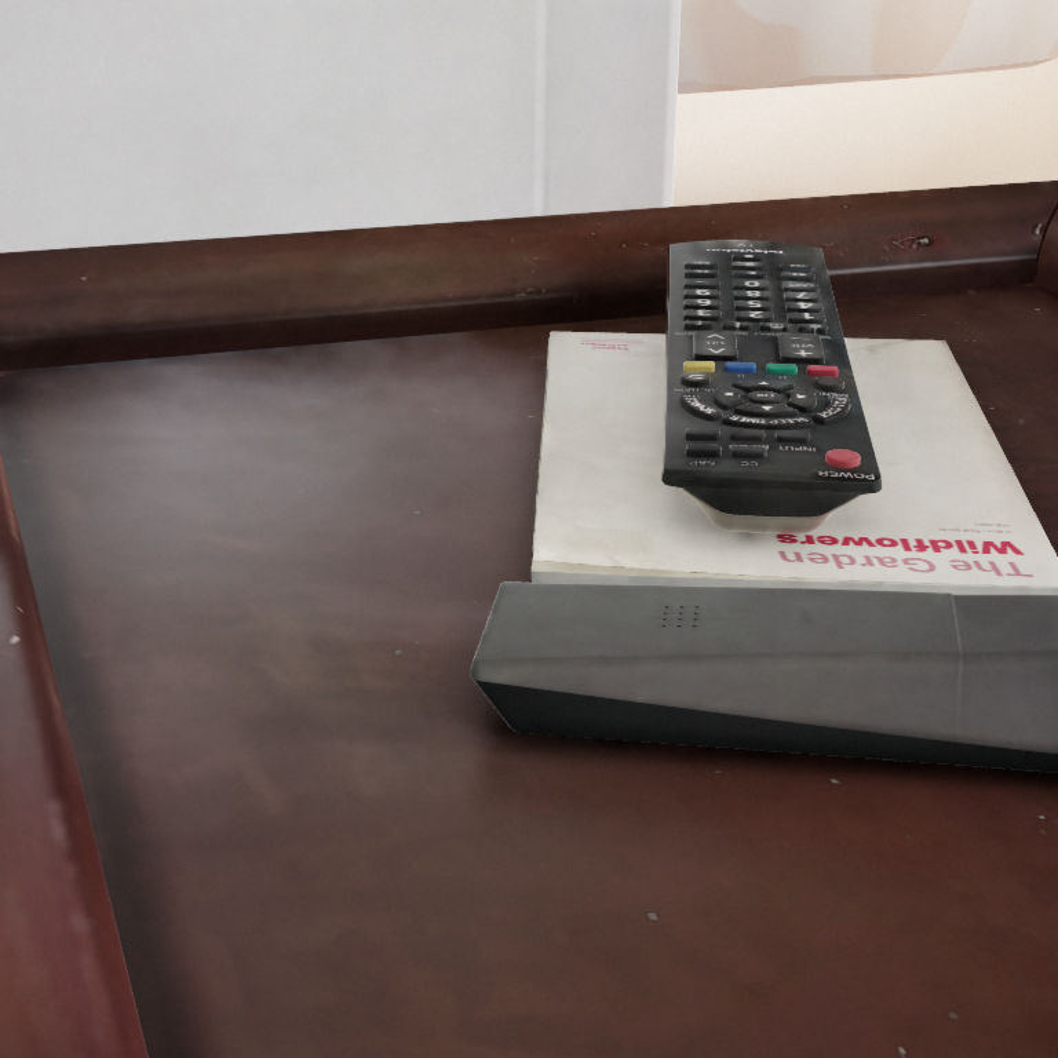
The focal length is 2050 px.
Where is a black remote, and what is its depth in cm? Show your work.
Location: (756, 354)
Opposite edges: (664, 386), (856, 386)
Span in pixels = 856 - 664 = 192 px
Real span ≈ 4.9 cm
Distance = focal length × real span / span in pixels = 2050 × 4.9 / 192 = 52.3 cm
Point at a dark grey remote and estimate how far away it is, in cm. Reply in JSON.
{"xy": [857, 692], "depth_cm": 40.0}
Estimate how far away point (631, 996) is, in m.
0.333
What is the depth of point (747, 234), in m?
0.700
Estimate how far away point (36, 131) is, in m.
1.681
